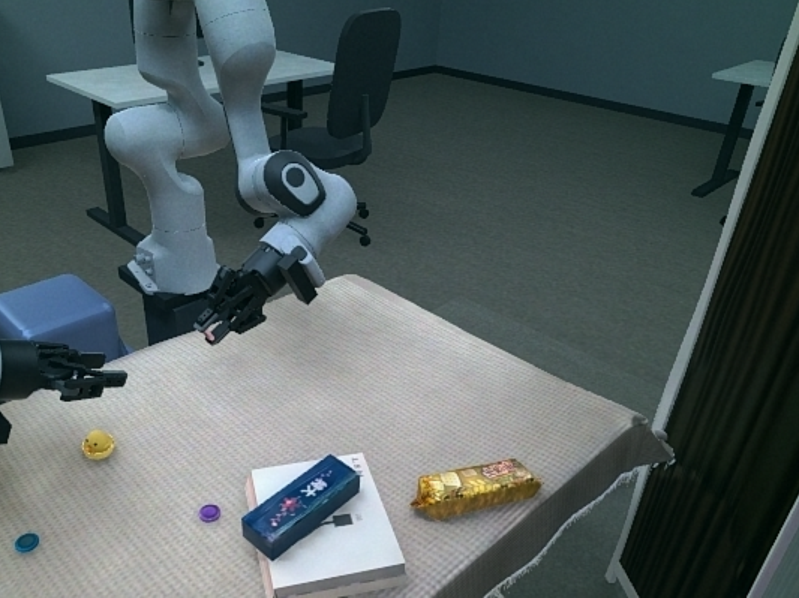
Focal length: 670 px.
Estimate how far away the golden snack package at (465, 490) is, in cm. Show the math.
Physical size ≈ 18.5 cm
Endpoints: (412, 501), (537, 476)
Size in pixels = √((537 − 412)² + (501 − 476)²) = 127 px
Depth = focal length × physical size / size in pixels = 670 × 18.5 / 127 = 97.6 cm
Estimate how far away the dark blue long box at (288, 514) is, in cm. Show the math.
Physical size ≈ 16.8 cm
Endpoints: (252, 544), (349, 466)
Size in pixels = √((349 − 252)² + (544 − 466)²) = 124 px
Depth = focal length × physical size / size in pixels = 670 × 16.8 / 124 = 90.8 cm
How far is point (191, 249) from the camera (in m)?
1.407
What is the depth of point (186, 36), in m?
1.200
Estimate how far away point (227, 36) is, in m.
1.021
